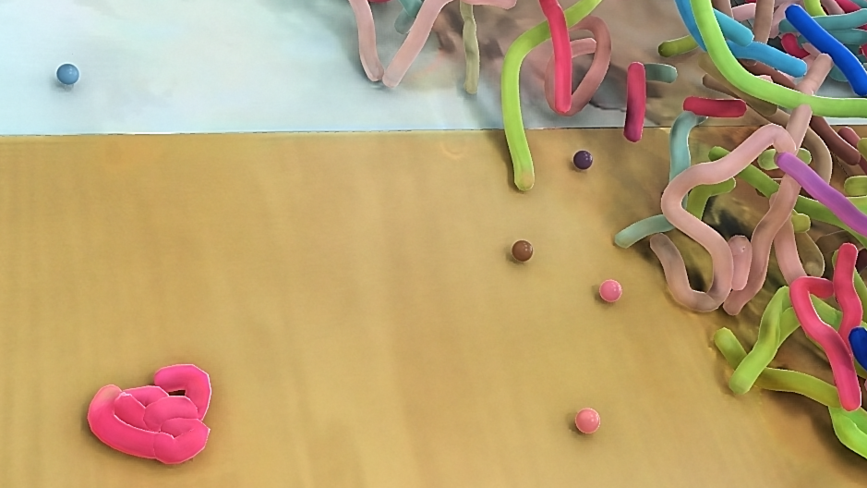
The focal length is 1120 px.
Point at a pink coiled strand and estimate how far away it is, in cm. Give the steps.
Location: (132, 409)
Endpoints: (87, 414), (205, 414)
Size in the image = 205 − 87 = 118 px
True size ≈ 3.0 cm
Distance = focal length × true size ÷ size in the image = 1120 × 3.0 ÷ 118 = 28.5 cm
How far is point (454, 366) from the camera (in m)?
0.335
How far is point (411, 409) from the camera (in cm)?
32.1
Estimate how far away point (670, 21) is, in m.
0.490
